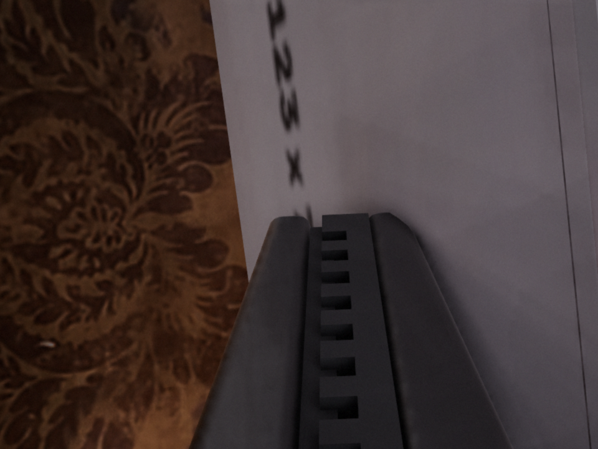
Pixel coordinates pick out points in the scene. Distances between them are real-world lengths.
The point at (517, 85) to the point at (397, 108), how far? Reply in plain English.
Answer:
Somewhere around 16 millimetres.
Say the depth of the point at (428, 255). Reply in plain English.
Answer:
Around 61 millimetres.
The point at (387, 83) is how far from the camera? Reply in plain English.
Answer:
63 millimetres from the camera.
How far back from the lens is the point at (517, 85)? Reply in plain English.
Answer:
47 millimetres from the camera.
